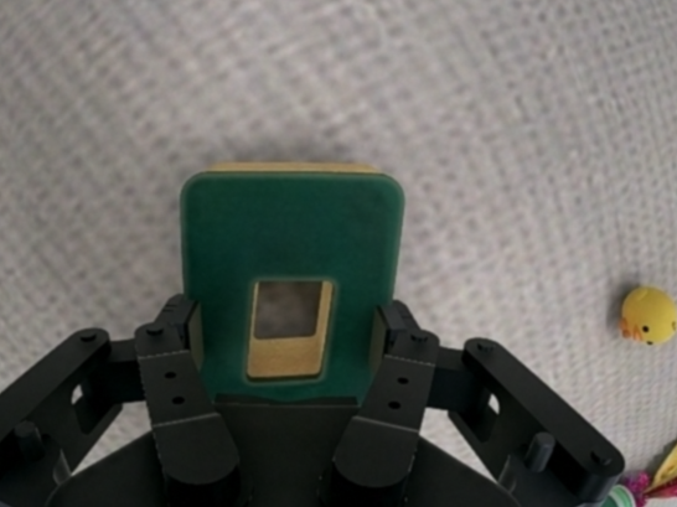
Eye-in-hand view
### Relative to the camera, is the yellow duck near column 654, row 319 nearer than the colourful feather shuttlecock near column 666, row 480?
yep

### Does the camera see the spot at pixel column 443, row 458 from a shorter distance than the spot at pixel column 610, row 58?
yep

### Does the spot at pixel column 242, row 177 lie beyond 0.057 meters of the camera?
yep

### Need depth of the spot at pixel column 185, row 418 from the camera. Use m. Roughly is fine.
0.07

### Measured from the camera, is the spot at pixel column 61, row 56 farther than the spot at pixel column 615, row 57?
nope

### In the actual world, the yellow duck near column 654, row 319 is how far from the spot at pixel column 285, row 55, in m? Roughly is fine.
0.22

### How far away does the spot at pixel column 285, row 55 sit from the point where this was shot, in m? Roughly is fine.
0.15

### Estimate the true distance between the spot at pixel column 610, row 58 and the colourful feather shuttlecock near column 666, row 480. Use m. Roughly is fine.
0.36

